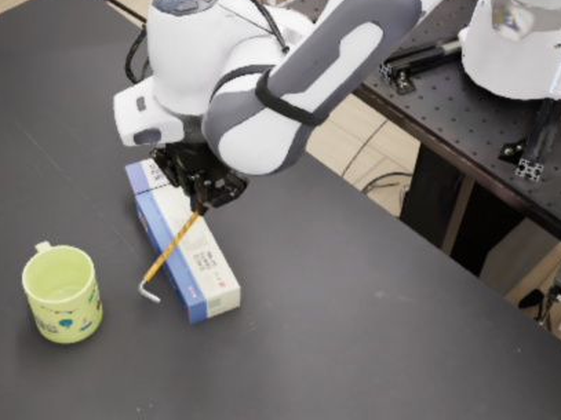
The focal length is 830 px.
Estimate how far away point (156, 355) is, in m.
1.046
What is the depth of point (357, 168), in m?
2.312
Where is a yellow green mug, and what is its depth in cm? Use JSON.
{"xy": [64, 294], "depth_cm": 109.1}
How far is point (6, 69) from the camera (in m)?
1.386
